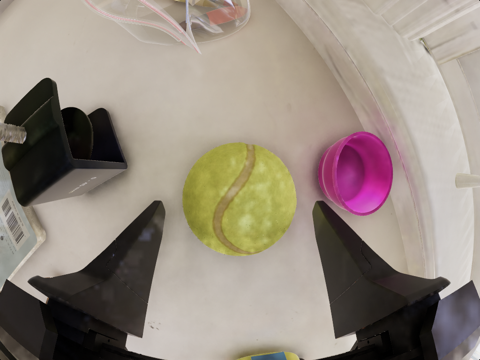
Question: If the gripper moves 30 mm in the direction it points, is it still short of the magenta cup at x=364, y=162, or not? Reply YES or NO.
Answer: YES

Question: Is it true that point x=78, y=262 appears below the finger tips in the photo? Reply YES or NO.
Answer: YES

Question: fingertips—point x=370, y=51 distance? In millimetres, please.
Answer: 113 mm

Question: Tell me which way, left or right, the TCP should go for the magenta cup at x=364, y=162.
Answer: right

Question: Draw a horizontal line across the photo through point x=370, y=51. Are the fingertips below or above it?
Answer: below

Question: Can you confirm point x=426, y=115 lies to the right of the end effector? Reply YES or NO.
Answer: YES

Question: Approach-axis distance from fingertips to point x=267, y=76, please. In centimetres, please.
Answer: 8.7 cm

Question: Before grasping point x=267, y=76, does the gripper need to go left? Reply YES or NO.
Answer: NO

